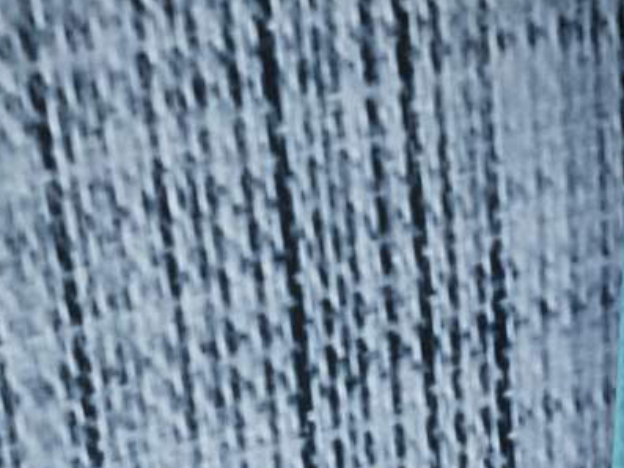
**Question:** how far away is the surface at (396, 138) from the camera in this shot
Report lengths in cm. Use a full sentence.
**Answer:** Along the camera's viewing axis, the surface at (396, 138) is 13.3 centimetres out.

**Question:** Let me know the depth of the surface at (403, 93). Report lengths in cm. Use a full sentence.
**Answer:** Judging by eye, the surface at (403, 93) is 13.2 centimetres from the camera.

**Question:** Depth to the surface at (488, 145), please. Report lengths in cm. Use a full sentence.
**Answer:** The surface at (488, 145) has a depth from the camera of 13.6 centimetres.

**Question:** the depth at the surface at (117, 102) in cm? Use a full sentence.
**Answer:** The distance from the camera to the surface at (117, 102) comes out to 12.5 centimetres.

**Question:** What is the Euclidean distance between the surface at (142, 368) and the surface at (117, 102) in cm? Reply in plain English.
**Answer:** Straight-line distance, the surface at (142, 368) to the surface at (117, 102): 2.2 centimetres.

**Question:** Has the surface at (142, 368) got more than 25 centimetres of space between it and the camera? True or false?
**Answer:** False.

